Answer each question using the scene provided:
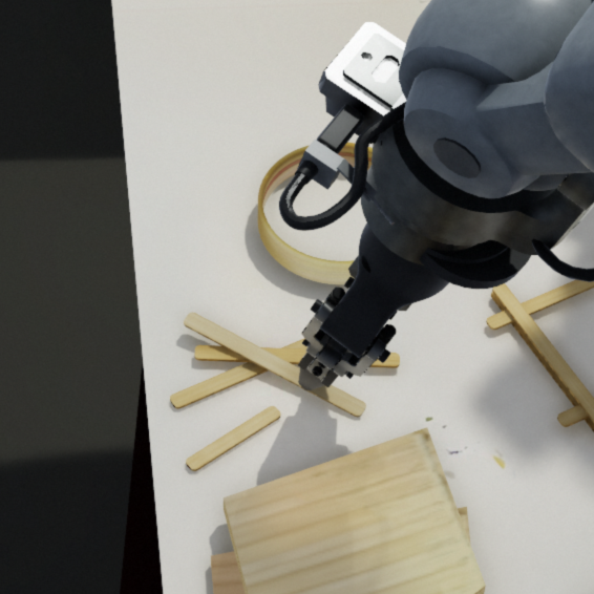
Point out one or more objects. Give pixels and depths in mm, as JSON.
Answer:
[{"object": "wooden panel", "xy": [303, 564], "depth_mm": 977}, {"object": "tan popsicle stick", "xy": [288, 375], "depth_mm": 1065}, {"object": "yellow tape roll", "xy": [285, 254], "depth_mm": 1110}, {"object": "short popsicle stick", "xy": [239, 432], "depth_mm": 1045}]

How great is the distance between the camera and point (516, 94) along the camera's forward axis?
74.4cm

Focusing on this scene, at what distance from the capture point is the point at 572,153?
0.734 meters

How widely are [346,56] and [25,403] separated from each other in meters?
1.119

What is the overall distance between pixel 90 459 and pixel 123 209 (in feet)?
1.047

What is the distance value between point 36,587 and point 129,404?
0.219 m

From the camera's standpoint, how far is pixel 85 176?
2100mm

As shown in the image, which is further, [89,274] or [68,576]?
[89,274]

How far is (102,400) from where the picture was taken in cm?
191.7

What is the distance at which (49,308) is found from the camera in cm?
198.7

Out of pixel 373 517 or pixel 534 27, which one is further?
pixel 373 517

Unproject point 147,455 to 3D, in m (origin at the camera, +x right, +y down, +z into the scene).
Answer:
(-0.086, 0.091, 1.121)

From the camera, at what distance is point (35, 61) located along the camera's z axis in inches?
86.92

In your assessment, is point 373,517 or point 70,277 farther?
point 70,277

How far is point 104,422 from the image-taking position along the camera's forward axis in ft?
6.234

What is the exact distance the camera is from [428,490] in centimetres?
100.6

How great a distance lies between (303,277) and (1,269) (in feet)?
3.130

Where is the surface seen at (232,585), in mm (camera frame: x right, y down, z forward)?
(-32, 145, 981)
